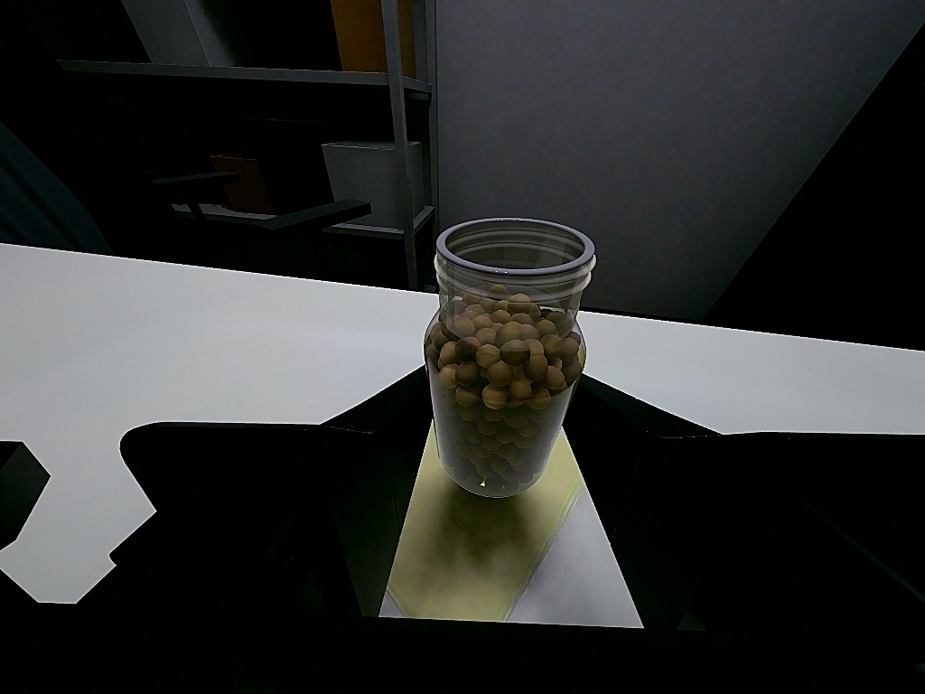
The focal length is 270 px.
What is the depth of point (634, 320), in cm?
27.6
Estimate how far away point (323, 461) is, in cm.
4.0
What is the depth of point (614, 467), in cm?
6.9
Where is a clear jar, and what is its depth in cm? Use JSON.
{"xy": [535, 287], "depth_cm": 5.1}
